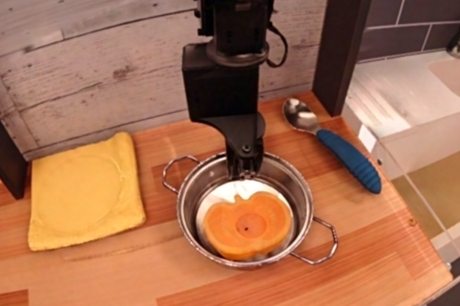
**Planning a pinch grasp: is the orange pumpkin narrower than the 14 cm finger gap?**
yes

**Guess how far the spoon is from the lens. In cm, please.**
28.4 cm

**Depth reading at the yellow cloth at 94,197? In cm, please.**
25.5 cm

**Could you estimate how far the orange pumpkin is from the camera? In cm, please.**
22.0 cm

